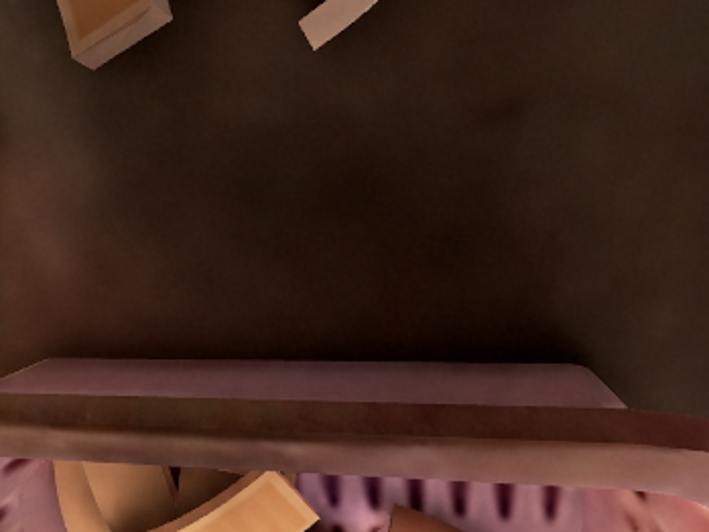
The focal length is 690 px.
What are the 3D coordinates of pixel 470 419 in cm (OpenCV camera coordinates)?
(1.9, 2.6, 11.4)

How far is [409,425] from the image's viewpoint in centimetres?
11.5

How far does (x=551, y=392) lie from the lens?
5.97 inches

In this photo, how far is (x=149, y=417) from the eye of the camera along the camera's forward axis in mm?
123

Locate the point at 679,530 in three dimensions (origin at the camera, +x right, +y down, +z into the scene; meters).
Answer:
(0.062, 0.051, 0.131)

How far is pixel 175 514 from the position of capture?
0.617 feet

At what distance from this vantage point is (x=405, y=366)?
17.4 cm

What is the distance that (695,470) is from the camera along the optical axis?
10.7 centimetres

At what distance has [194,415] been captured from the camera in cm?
12.3

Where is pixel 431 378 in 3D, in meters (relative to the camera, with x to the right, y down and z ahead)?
(0.018, 0.028, 0.164)

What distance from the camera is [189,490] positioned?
7.09 inches

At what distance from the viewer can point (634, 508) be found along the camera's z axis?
0.491 feet
